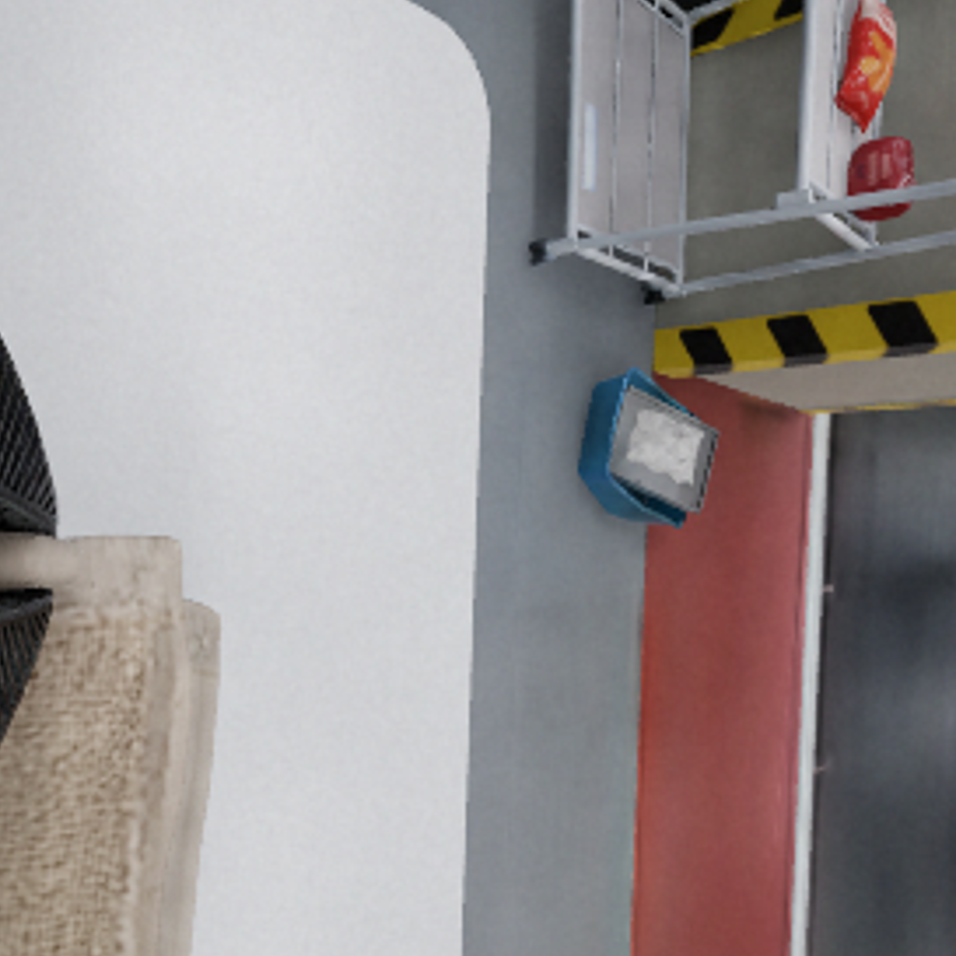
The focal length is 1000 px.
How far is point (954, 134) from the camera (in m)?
1.686
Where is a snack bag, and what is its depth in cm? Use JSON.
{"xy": [873, 36], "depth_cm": 154.5}
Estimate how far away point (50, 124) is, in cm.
32.0
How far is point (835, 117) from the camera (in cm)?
157.3
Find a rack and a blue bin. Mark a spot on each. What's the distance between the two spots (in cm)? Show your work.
Rack: pixel (628, 180), depth ~ 184.0 cm
Blue bin: pixel (649, 478), depth ~ 193.8 cm
Gap across the image ~ 54.0 cm
Depth gap = 193.8 - 184.0 = 9.8 cm
Distance = sqrt(gap across the image**2 + depth gap**2) = sqrt(54.0**2 + 9.8**2) = 54.9 cm
